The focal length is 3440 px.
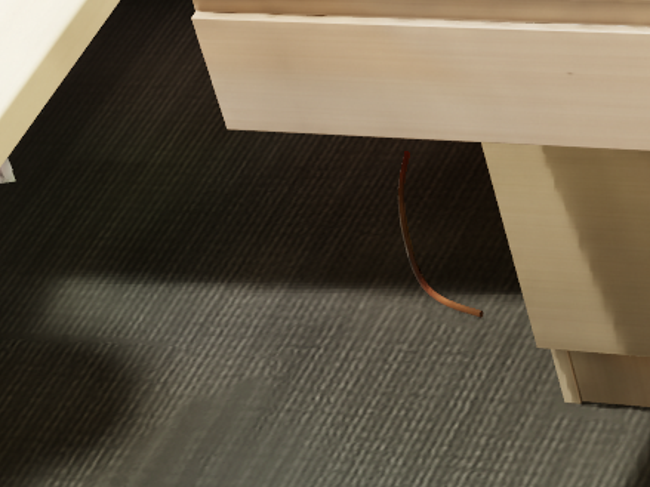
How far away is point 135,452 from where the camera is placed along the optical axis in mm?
2978

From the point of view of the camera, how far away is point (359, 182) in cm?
323.2

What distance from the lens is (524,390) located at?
9.533 feet

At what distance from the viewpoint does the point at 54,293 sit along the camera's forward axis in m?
3.21

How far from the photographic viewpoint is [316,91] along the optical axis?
7.521 ft

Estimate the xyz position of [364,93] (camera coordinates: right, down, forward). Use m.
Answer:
(0.026, -0.099, 2.275)

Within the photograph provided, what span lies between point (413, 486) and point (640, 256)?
29.1 cm

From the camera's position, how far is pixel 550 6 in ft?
7.12

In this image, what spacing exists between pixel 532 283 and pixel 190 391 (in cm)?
39.7

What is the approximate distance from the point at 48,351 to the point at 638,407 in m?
0.59

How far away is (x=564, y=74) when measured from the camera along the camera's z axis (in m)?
2.19

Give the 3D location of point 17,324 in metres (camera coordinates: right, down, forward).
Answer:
(-0.285, 0.075, 3.187)

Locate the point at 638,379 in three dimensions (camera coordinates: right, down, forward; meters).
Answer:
(0.258, 0.112, 2.827)

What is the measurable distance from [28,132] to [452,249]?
0.56m

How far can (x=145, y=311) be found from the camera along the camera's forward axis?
10.333 ft

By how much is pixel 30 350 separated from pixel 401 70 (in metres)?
0.98

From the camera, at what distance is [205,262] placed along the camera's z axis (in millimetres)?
3190
